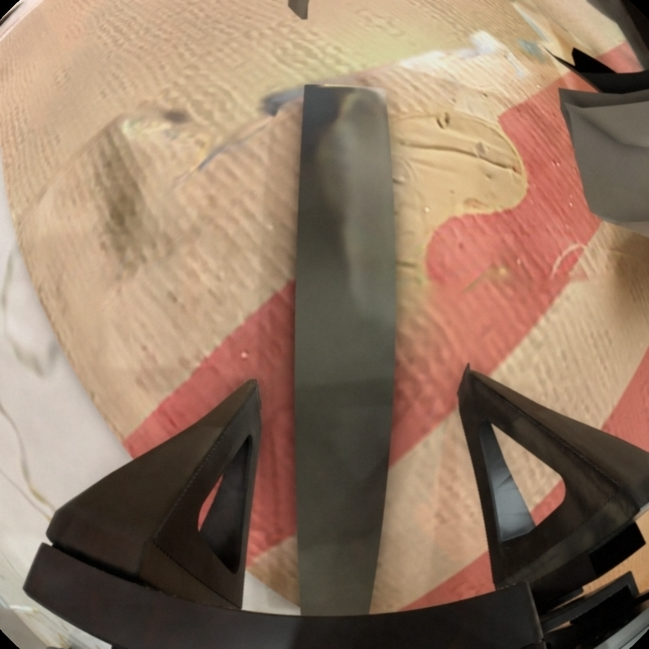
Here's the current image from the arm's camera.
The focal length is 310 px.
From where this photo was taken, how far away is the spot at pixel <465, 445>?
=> 4.6 inches
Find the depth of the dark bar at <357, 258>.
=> 4.0 inches
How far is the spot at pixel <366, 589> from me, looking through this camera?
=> 4.0 inches
